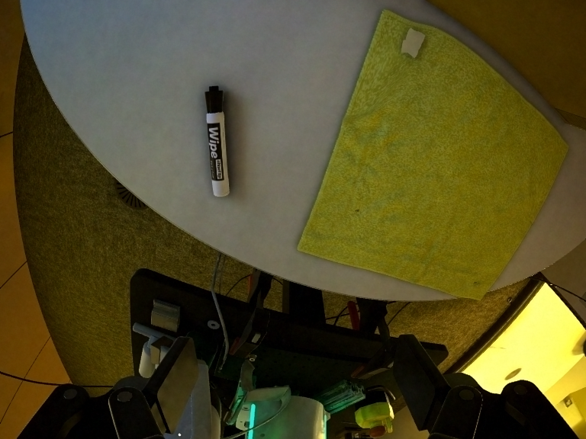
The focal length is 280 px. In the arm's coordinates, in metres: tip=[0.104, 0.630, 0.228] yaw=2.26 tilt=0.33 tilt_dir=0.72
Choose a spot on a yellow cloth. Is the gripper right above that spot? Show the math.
Yellow cloth: pixel (429, 182)
Spot straight below the gripper: (291, 178)
Gap right in the picture ≈ 0.167 m
Gap up in the picture ≈ 0.000 m
Picture right, in the arm's axes = (cos(yaw), sin(yaw)) = (cos(2.26), sin(2.26)) = (-0.636, 0.772)
Picture up, in the arm's axes = (-sin(yaw), cos(yaw)) = (-0.772, -0.636)
Move = gap right · picture right + gap up · picture up = 0.167 · (-0.636, 0.772) + 0.000 · (-0.772, -0.636) = (-0.106, 0.129) m
Target = tip + move = (0.104, 0.630) + (-0.106, 0.129) = (-0.002, 0.759) m
Length of the move = √((-0.106)² + 0.129²) = 0.167 m
Lined up (within 0.02 m)? 0.167 ≥ 0.02, so no
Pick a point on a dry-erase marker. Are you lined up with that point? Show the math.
Dry-erase marker: pixel (220, 177)
Spot straight below the gripper: (291, 178)
Gap right in the picture ≈ -0.076 m
Gap up in the picture ≈ 0.010 m
Picture right, in the arm's axes = (cos(yaw), sin(yaw)) = (cos(2.26), sin(2.26)) = (-0.636, 0.772)
Picture up, in the arm's axes = (-sin(yaw), cos(yaw)) = (-0.772, -0.636)
Move = gap right · picture right + gap up · picture up = -0.076 · (-0.636, 0.772) + 0.010 · (-0.772, -0.636) = (0.041, -0.065) m
Target = tip + move = (0.104, 0.630) + (0.041, -0.065) = (0.145, 0.565) m
Length of the move = √(0.041² + (-0.065)²) = 0.077 m
Lined up (within 0.02 m)? 0.077 ≥ 0.02, so no
